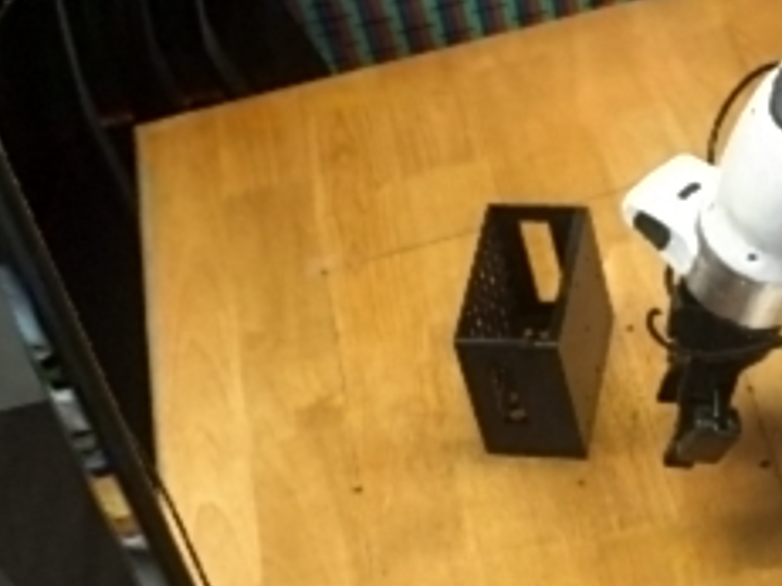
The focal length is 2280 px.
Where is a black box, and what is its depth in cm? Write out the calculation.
Location: (573, 364)
Opposite edges: (510, 457), (556, 203)
Apparent span = sqrt((556 - 510)^2 + (457 - 203)^2) = 258 px
Real span: about 19.1 cm
Distance from the camera = focal length * real span / apparent span = 2280 * 19.1 / 258 = 168.8 cm
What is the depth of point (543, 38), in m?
2.028
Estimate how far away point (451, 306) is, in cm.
181.8
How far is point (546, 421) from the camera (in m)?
1.660
